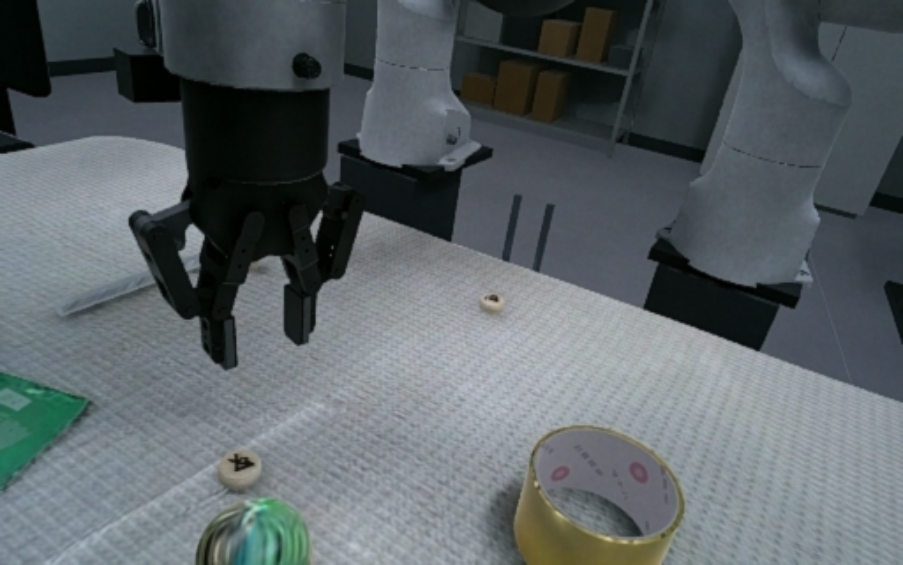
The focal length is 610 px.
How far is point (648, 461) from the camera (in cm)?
36.7
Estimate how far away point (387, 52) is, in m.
0.855
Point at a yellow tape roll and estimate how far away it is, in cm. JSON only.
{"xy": [537, 521], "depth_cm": 33.2}
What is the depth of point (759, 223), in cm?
68.0
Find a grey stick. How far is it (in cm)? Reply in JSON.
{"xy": [83, 299], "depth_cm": 49.6}
